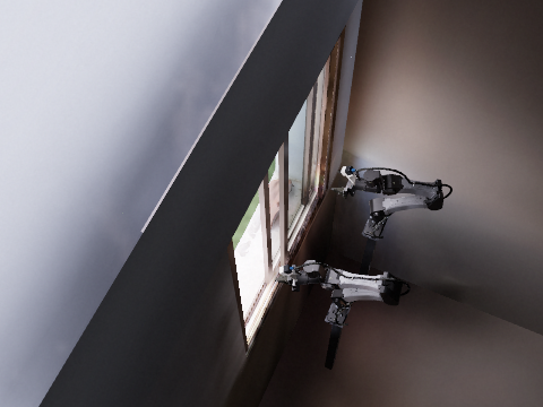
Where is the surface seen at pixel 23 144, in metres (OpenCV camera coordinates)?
(-0.460, -0.110, 1.275)

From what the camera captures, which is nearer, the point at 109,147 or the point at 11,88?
the point at 11,88

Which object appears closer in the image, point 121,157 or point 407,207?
point 121,157

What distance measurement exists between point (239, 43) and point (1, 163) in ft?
3.572

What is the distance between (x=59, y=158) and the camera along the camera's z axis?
55.61 inches

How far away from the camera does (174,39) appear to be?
5.622ft

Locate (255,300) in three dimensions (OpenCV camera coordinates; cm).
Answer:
(-7.2, 42.6, 303.4)

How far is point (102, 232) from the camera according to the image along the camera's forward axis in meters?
1.732

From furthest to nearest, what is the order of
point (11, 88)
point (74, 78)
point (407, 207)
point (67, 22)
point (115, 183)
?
point (407, 207)
point (115, 183)
point (74, 78)
point (67, 22)
point (11, 88)

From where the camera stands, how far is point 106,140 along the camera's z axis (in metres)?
1.576

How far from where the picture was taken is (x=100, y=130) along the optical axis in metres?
1.529

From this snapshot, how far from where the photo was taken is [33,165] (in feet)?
4.372

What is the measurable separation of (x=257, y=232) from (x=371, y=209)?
1.790 feet

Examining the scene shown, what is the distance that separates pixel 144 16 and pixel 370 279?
1.578m

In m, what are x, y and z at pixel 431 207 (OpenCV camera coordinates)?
(0.713, 0.018, 3.067)

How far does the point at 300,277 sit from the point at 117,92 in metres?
1.524

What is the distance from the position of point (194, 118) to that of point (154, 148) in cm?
23.2

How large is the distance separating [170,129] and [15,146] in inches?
26.62

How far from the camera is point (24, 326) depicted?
1.533 m

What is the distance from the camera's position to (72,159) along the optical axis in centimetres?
146.5

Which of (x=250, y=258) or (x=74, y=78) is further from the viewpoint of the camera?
(x=250, y=258)

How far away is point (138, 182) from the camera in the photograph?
1828 mm

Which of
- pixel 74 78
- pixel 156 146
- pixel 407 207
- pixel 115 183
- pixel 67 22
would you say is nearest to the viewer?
pixel 67 22
